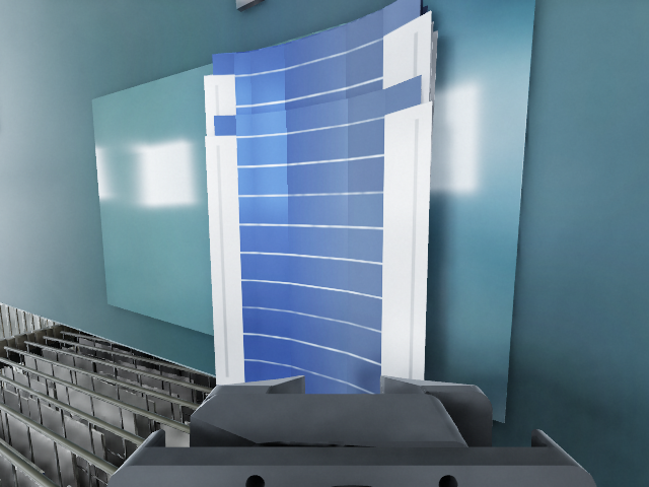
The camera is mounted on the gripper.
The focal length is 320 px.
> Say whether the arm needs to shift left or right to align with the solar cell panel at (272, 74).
left
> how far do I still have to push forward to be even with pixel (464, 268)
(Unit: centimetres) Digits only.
0.9
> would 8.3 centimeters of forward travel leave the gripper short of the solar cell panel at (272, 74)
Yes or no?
No.
